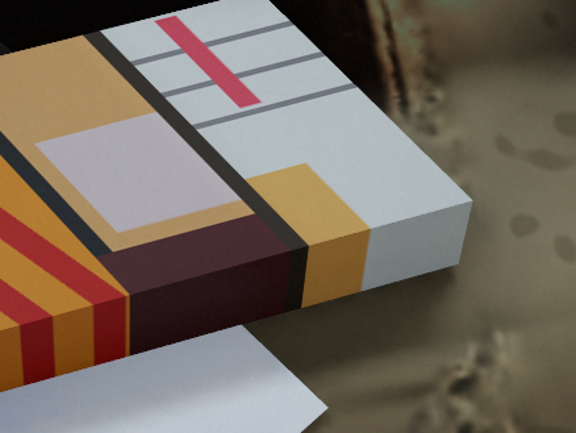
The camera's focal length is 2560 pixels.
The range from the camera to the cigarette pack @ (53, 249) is 45.3 cm.
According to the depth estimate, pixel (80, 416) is 46.2 cm from the camera.
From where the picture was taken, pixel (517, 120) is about 50.3 cm away.
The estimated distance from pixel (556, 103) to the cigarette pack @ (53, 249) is 11.1 cm.
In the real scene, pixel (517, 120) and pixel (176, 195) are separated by 7.9 cm, point to point.
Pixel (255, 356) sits 47.0 cm from the camera.
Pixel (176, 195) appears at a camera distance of 46.1 cm.
